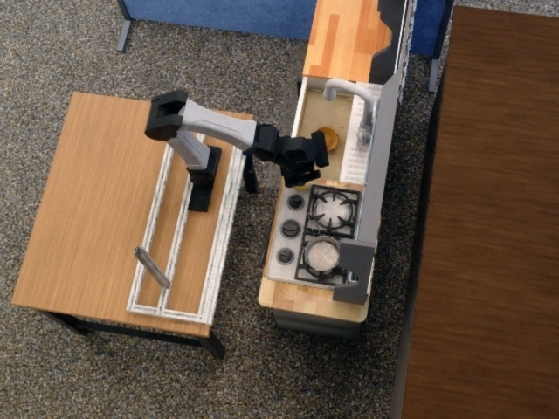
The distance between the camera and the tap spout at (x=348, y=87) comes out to 1.96 metres.
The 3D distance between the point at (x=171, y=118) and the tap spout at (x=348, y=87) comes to 0.49 metres.
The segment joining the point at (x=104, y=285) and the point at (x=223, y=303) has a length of 0.59 metres.
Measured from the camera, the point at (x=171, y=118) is 1.74 metres away.
